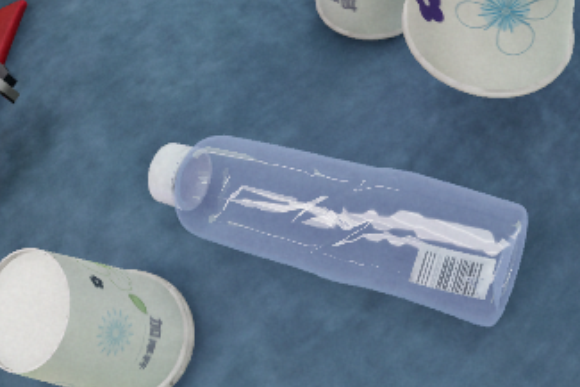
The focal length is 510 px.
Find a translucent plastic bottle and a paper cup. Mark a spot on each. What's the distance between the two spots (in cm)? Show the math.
Translucent plastic bottle: pixel (368, 239), depth ≈ 19.8 cm
Paper cup: pixel (509, 24), depth ≈ 14.6 cm
Offset in the image plane ≈ 8.3 cm
Depth offset = 19.8 - 14.6 = 5.2 cm
Total distance = √(offset in the image plane² + depth offset²) = √(8.3² + 5.2²) = 9.8 cm
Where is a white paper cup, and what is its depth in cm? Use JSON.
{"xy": [81, 329], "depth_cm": 18.6}
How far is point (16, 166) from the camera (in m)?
0.339
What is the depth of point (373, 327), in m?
0.237
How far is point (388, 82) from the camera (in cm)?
27.5
